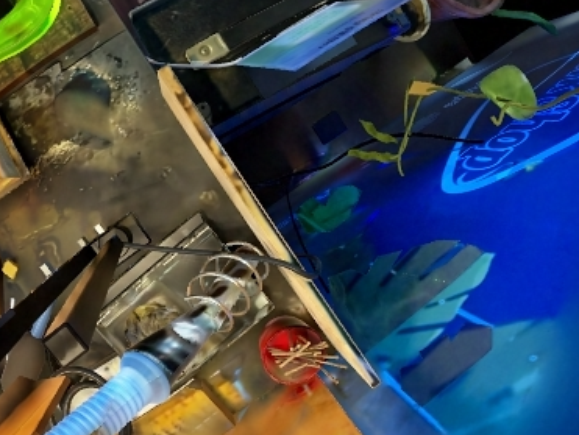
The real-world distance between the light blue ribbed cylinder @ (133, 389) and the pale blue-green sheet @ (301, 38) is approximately 36.4 cm.
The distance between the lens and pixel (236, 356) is 35.9 cm.
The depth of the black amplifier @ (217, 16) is 47.3 cm.
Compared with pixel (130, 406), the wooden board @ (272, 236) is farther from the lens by 8.0 cm.
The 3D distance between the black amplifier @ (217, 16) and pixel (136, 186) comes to 26.0 cm.
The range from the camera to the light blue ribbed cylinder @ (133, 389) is 19.4 cm.
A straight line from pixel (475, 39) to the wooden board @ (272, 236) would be 144.2 cm long.
